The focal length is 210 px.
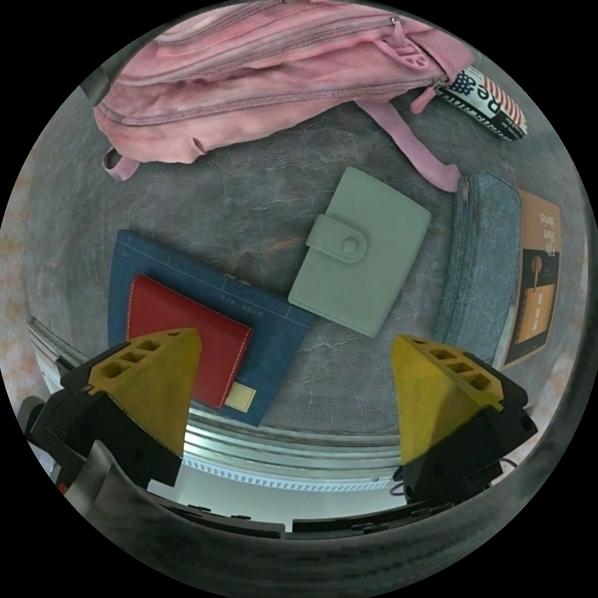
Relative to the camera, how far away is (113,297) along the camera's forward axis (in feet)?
0.475

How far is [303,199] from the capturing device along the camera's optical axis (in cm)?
13.8

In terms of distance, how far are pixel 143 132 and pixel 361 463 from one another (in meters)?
0.403

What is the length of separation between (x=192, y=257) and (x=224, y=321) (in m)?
0.060

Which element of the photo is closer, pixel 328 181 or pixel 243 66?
pixel 243 66

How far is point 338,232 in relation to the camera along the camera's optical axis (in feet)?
0.421

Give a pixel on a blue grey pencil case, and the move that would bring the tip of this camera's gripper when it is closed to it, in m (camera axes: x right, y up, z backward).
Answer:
(479,281), offset (0.131, 0.032, -0.009)

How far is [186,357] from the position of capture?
0.085 m

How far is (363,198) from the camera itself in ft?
0.406

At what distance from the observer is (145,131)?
0.081 m

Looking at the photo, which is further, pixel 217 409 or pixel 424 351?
pixel 217 409

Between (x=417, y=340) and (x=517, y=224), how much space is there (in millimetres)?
152

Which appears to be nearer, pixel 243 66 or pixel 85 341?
pixel 243 66

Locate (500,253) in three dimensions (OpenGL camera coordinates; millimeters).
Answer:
(154, 35, -107)

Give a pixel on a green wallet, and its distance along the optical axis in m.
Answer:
(361, 268), 0.135 m

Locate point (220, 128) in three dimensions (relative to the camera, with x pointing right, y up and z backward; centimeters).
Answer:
(-4.5, 9.8, -8.7)

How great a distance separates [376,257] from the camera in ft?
0.437

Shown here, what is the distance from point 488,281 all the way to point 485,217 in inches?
1.84

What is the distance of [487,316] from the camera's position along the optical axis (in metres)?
0.120
